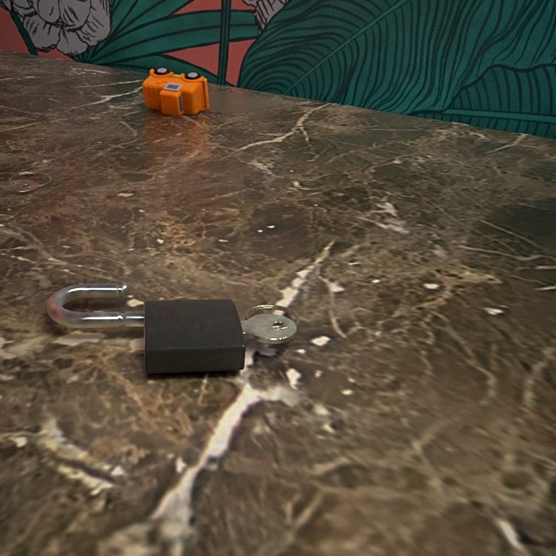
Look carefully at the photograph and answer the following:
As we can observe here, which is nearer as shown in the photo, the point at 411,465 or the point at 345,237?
the point at 411,465

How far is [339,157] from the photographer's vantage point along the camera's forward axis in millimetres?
426

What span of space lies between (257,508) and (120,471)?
0.111 ft

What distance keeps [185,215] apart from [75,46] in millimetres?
575

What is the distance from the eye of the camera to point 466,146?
0.483 metres

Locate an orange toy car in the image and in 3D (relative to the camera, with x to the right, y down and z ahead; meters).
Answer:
(192, 100), at (-0.064, -0.132, 0.492)

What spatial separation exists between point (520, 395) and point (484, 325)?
0.042 m

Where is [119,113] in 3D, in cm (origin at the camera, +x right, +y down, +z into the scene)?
(-11.8, -12.2, 49.0)

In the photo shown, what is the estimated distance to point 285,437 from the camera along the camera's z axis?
17.1cm

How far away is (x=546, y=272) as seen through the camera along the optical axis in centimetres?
28.4

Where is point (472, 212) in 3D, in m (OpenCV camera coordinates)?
(0.102, -0.035, 0.348)

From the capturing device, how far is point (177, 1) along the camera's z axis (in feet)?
2.339

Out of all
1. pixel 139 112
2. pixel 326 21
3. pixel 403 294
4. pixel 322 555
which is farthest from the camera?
pixel 326 21

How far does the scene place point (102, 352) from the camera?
7.87 inches

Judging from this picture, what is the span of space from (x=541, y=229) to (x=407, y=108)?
1.161 feet

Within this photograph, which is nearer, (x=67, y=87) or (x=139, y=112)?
(x=139, y=112)

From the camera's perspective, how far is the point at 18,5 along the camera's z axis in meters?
0.801

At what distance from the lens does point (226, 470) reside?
0.519 ft

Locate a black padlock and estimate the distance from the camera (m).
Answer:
[211, 347], 0.187 m
